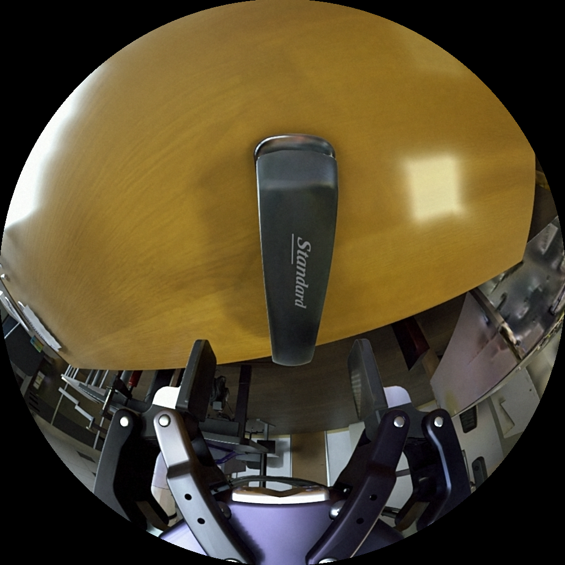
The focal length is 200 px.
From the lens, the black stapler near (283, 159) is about 6.4 cm away.
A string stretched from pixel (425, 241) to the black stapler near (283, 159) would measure 12.8 cm.
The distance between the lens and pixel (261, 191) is 6.2 cm.
